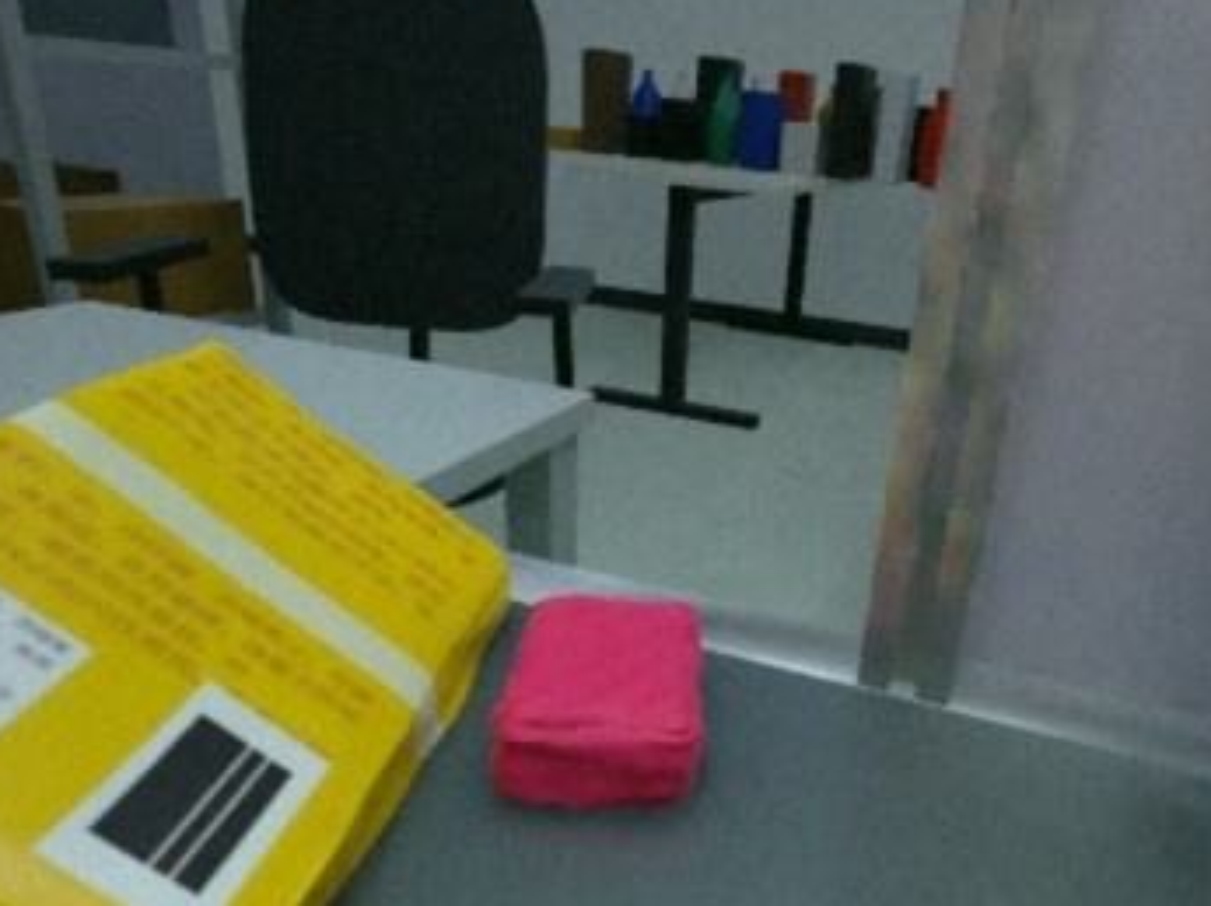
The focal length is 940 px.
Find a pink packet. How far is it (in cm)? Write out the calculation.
Position in the image: (631, 729)
Edge pixels: (500, 701), (700, 701)
Size in the image = 700 - 500 = 200 px
True size ≈ 5.0 cm
Distance from the camera = focal length · true size / size in the image = 940 · 5.0 / 200 = 23.5 cm
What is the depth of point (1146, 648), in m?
0.31
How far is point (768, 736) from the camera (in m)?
0.27
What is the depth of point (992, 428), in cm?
25.6
